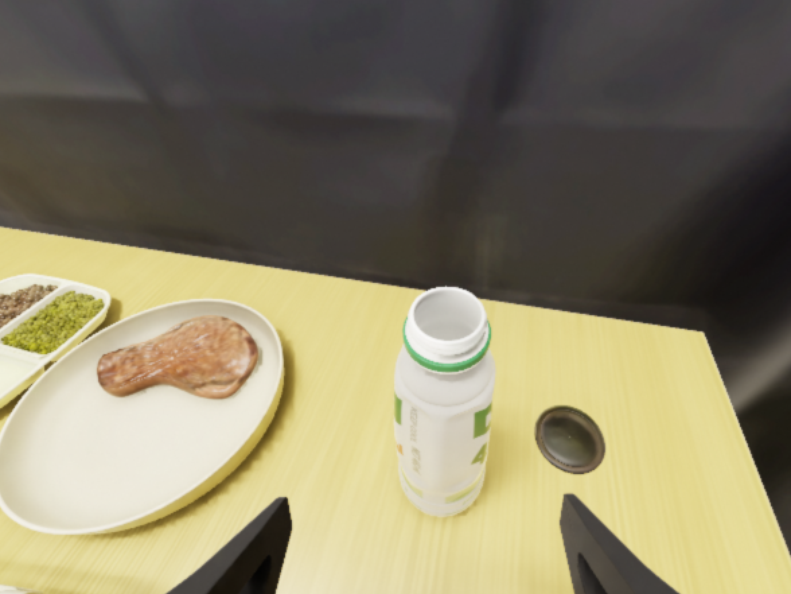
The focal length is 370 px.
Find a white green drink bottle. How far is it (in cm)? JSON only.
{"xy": [443, 404], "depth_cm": 17.2}
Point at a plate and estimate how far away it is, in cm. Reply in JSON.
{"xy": [119, 451], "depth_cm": 30.7}
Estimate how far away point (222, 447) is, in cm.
31.0
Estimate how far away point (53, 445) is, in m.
0.309
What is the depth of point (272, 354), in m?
0.369
